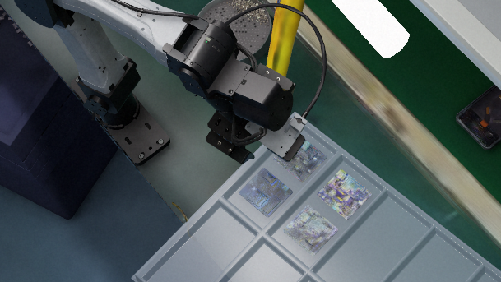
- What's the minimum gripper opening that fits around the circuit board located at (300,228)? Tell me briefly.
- 0.07 m or so.
